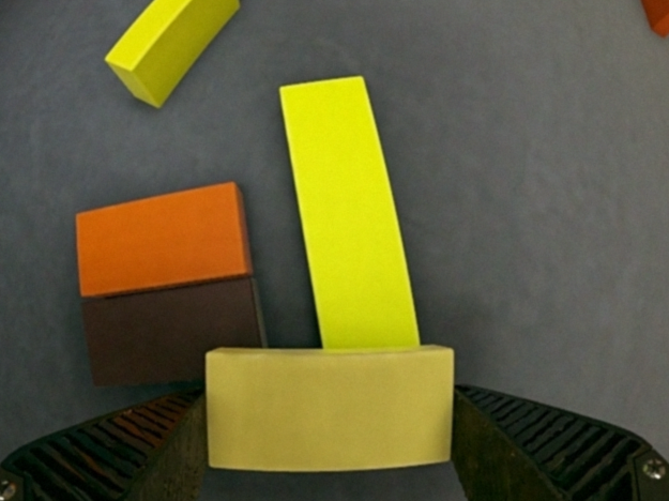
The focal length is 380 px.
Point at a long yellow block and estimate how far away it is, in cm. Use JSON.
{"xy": [347, 213], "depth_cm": 11.2}
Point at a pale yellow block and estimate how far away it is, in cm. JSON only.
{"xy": [252, 420], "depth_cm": 7.9}
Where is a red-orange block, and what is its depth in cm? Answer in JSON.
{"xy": [657, 11], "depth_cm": 13.3}
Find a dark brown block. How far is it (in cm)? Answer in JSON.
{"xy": [146, 335], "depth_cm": 10.7}
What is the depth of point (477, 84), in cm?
13.5
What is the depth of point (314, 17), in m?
0.140
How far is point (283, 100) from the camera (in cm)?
11.8
